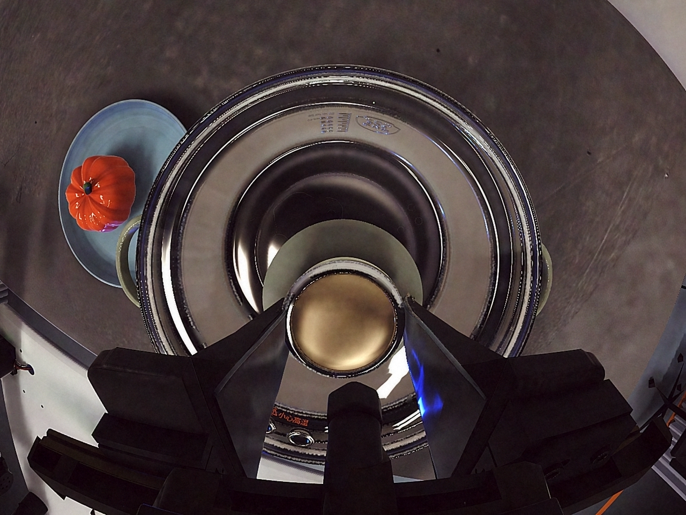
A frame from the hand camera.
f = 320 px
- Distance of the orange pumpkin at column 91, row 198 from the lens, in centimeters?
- Approximately 23.8 cm.
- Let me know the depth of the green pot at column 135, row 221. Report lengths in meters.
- 0.181 m or so.
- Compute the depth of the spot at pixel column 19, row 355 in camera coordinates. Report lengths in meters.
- Its depth is about 0.319 m.
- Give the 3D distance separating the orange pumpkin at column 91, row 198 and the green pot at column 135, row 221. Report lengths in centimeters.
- I get 12.2 cm.
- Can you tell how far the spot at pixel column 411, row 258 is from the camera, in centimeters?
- That's 13.8 cm.
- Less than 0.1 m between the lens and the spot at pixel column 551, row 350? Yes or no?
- no
